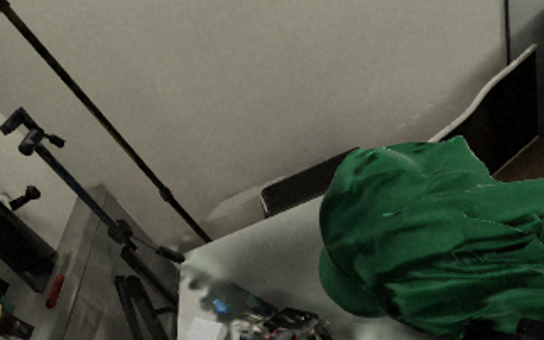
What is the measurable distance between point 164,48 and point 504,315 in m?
1.272

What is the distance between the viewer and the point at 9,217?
121.7cm

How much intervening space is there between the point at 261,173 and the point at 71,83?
0.916 m

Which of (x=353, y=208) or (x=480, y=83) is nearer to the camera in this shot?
(x=353, y=208)

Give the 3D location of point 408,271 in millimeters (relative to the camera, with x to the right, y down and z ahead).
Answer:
(217, 182, 686)

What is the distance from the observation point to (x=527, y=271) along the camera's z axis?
636mm

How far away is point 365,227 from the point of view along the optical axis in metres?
0.709

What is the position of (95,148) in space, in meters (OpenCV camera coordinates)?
(-0.752, -0.072, 1.588)

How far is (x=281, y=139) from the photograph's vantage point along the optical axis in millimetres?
1715

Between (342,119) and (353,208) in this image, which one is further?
(342,119)

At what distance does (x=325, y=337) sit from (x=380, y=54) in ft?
3.768

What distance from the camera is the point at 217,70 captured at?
1.519 m

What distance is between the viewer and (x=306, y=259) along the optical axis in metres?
0.964

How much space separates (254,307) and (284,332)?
128mm

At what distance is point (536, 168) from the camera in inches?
73.57

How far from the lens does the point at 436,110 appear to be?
1.767 meters

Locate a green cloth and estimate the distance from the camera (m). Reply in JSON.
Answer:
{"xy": [387, 213], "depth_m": 0.718}
